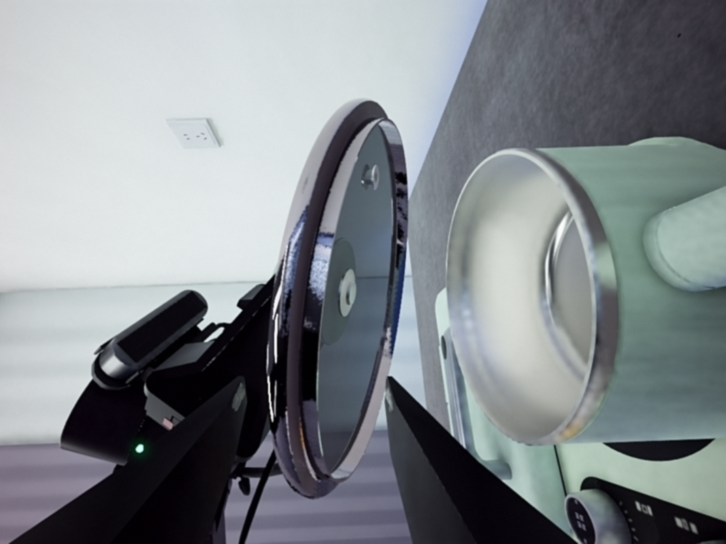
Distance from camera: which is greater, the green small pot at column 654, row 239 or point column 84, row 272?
point column 84, row 272

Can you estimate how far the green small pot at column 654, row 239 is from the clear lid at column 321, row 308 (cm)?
around 12.1 cm

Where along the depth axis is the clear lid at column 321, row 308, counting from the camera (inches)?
around 3.1 in

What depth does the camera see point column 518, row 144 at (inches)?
around 16.9 in

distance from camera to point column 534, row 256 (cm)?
around 27.7 cm

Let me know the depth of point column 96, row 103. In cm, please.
around 59.1 cm

